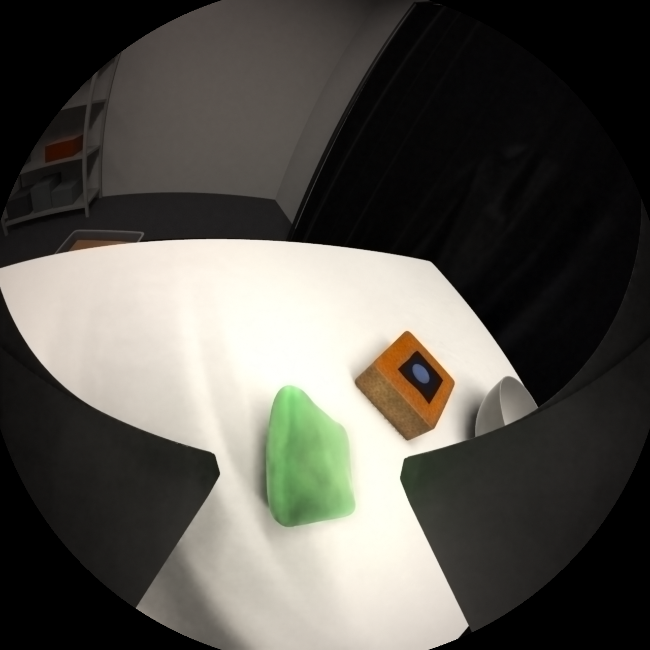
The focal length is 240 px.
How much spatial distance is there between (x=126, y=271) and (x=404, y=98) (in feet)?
4.288

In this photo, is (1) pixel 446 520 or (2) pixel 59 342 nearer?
(1) pixel 446 520

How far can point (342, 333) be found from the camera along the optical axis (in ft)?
0.905

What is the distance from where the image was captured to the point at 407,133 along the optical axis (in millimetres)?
795

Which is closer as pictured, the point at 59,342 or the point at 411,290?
the point at 59,342

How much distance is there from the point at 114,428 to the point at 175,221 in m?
1.955

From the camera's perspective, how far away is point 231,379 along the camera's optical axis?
18.4 centimetres

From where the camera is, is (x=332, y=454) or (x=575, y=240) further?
(x=575, y=240)

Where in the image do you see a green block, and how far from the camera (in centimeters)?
[321, 466], 11.5 centimeters

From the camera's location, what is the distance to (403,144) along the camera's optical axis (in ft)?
2.664

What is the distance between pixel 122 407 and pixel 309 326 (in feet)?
0.666

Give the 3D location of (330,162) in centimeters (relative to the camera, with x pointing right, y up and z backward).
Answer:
(3.7, 102.2, -123.2)

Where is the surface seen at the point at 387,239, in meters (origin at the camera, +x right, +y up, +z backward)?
(0.291, 0.395, -1.017)

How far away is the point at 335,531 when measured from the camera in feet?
0.431

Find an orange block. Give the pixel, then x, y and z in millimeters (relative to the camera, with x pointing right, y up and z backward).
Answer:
[402, 387], at (72, -58, -205)

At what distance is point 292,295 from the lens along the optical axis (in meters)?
0.282

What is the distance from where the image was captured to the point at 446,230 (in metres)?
0.772

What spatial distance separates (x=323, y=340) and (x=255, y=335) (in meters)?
0.075

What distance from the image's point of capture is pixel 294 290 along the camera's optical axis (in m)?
0.290
